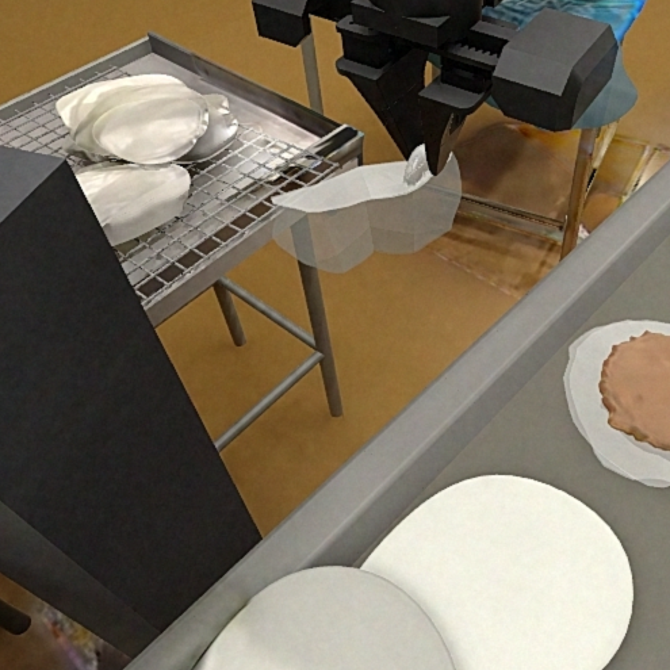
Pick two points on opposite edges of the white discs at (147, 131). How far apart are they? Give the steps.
Physical size ≈ 11.5 cm
Edges: (94, 137), (198, 127)
Size in pixels = √((198 − 94)² + (137 − 127)²) = 104 px
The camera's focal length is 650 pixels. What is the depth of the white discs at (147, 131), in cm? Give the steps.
Distance = focal length × physical size ÷ size in pixels = 650 × 11.5 ÷ 104 = 71.9 cm
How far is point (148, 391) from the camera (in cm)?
44.9
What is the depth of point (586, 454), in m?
0.416
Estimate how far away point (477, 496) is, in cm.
38.6
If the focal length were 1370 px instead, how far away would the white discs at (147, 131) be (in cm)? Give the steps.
Distance = focal length × physical size ÷ size in pixels = 1370 × 11.5 ÷ 104 = 151.5 cm
